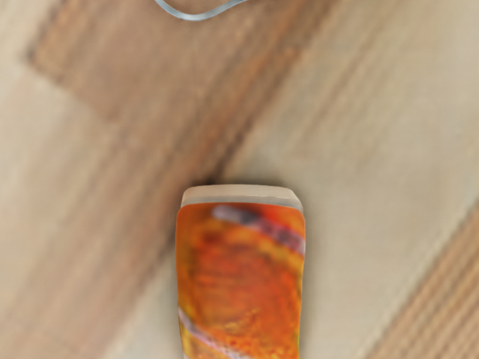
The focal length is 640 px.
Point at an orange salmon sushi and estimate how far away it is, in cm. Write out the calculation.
Pixel: (264, 238)
Opposite edges: (177, 299), (301, 299)
Size in the image = 301 - 177 = 124 px
Real size ~ 2.9 cm
Depth = focal length * real size / size in the image = 640 * 2.9 / 124 = 15.0 cm
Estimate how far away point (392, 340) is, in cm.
17.7
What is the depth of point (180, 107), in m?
0.167
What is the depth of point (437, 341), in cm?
17.7
